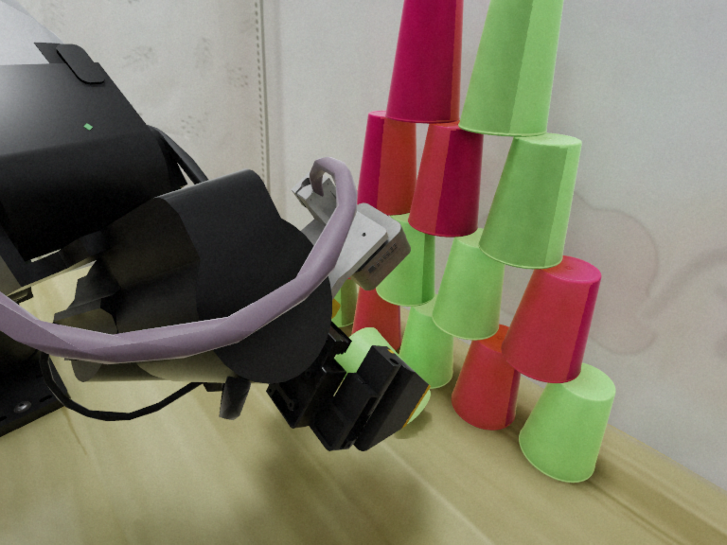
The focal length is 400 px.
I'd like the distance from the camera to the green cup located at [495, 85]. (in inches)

about 10.1in

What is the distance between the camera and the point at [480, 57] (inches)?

about 10.3in

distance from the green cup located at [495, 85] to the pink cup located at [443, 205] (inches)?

about 3.6in

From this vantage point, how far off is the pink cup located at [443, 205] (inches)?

about 12.5in

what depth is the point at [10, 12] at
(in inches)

about 6.4in

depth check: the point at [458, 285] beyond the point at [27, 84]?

yep

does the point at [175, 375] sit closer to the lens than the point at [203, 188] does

nope

